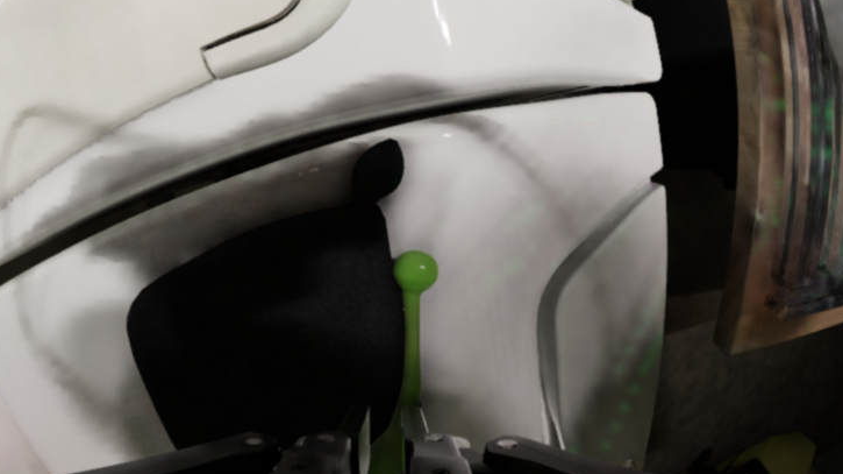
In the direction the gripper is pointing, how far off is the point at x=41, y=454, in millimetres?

99 millimetres

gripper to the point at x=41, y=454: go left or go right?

left

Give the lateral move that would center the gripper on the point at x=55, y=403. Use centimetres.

left: 25.2 centimetres

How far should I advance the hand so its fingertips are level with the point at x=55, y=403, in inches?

2.7 inches

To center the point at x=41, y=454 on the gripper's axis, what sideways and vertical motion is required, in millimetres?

left: 328 millimetres; down: 97 millimetres

